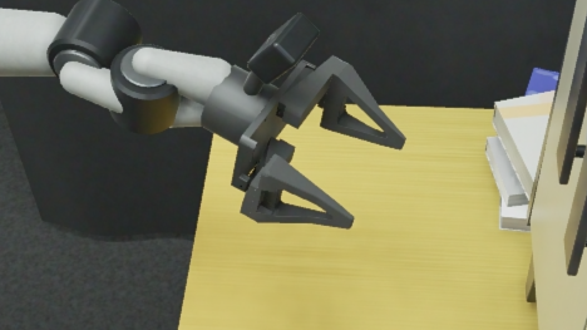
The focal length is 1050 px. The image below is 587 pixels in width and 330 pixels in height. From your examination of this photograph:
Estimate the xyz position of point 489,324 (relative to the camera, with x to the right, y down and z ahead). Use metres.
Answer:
(0.194, 0.158, 1.056)

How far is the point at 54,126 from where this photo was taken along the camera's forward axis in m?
1.81

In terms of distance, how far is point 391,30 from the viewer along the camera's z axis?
5.268ft

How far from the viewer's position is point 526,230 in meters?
1.13

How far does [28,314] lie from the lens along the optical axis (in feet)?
6.42

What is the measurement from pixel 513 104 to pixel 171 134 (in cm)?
83.0

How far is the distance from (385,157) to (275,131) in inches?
14.57

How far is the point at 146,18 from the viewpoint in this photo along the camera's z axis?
162.7 cm

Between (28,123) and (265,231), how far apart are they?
2.720 feet

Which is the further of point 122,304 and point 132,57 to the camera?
point 122,304

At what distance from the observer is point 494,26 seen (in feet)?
5.22

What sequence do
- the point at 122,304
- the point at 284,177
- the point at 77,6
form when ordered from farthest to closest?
the point at 122,304 > the point at 77,6 > the point at 284,177

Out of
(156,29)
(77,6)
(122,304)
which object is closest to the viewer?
(77,6)

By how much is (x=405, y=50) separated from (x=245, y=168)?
33.51 inches

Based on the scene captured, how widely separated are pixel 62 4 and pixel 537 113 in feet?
2.67

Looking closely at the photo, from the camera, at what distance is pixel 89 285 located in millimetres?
1999

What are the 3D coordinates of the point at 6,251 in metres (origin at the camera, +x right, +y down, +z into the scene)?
(-0.567, 0.171, 2.059)

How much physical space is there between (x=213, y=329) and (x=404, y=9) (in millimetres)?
696

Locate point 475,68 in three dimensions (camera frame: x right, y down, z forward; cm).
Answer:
(28.3, -15.0, 165.4)

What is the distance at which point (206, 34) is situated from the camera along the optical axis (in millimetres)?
1631

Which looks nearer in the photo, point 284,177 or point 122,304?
point 284,177

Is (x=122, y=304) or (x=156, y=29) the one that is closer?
(x=156, y=29)

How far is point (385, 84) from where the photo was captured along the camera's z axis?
1687mm
